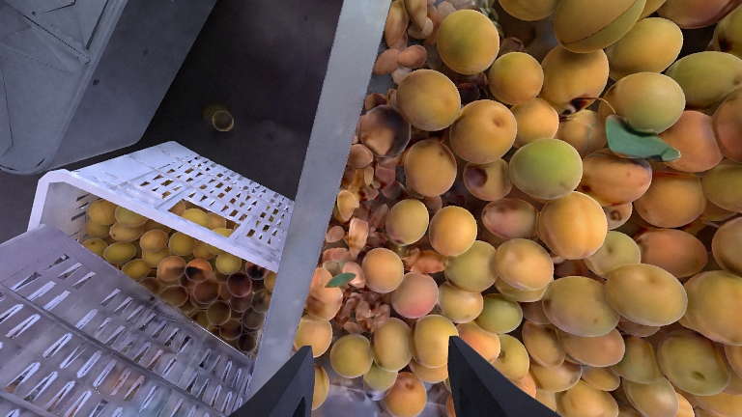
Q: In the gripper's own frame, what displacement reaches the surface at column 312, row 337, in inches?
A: left 2 inches, down 5 inches and forward 6 inches
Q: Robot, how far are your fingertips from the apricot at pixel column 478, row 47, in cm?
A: 18 centimetres
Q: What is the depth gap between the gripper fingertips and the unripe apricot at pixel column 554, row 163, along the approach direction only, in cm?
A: 12 centimetres
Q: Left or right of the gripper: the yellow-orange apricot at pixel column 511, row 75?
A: right
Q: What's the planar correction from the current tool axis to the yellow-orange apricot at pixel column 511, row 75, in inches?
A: right 3 inches and up 4 inches
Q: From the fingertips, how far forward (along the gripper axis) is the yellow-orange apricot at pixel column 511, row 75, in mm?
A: 142 millimetres
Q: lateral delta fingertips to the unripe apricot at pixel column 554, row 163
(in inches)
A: right 4 inches
